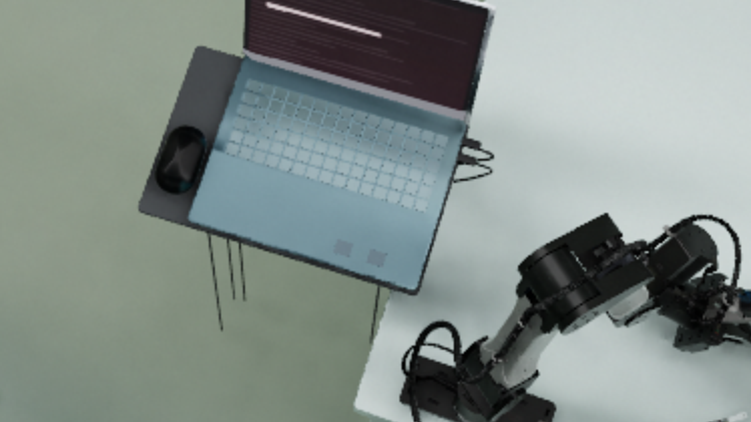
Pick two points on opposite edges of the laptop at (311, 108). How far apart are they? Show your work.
Physical size ≈ 31.5 cm
Edges: (232, 87), (459, 149)
Size in the image = sqrt((459 - 232)^2 + (149 - 87)^2) = 235 px
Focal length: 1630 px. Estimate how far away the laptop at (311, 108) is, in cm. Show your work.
Distance = focal length * physical size / size in the image = 1630 * 31.5 / 235 = 218.5 cm
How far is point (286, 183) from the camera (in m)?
2.16
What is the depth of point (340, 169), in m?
2.16
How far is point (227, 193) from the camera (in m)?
2.16
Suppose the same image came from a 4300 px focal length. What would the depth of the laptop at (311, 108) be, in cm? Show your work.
Distance = focal length * physical size / size in the image = 4300 * 31.5 / 235 = 576.4 cm
